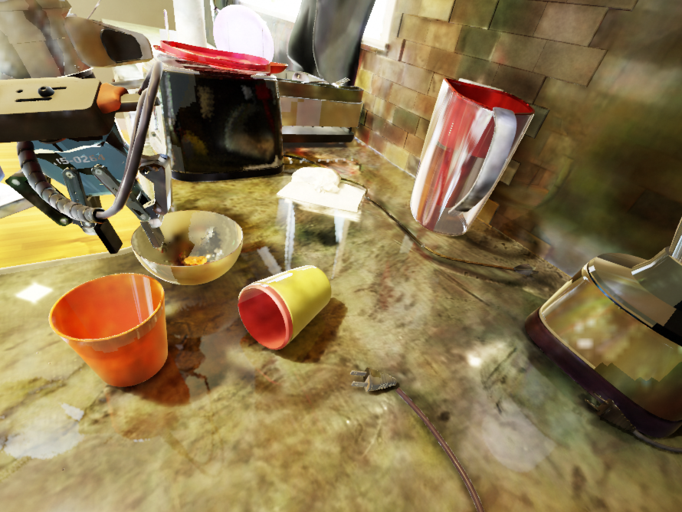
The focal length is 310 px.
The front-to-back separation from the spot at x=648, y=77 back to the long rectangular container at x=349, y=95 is 43.3 cm.
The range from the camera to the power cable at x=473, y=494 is 25.1 cm.
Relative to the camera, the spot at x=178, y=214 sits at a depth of 42.6 cm.
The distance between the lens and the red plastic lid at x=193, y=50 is 61.6 cm.
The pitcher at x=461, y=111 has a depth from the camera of 48.0 cm.
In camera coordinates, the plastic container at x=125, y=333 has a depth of 24.1 cm.
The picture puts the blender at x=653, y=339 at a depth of 30.5 cm.
